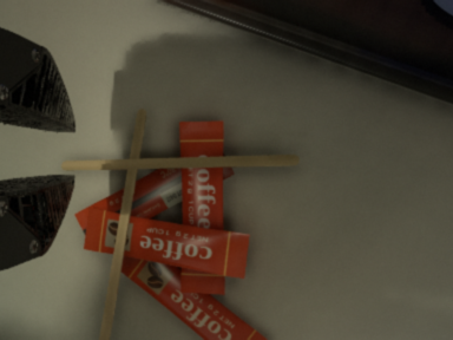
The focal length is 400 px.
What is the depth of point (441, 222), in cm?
21.7
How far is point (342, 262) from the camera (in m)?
0.225
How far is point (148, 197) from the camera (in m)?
0.234
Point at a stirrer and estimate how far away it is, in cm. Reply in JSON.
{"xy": [171, 162], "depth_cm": 22.5}
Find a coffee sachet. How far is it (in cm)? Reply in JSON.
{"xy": [166, 248], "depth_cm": 22.3}
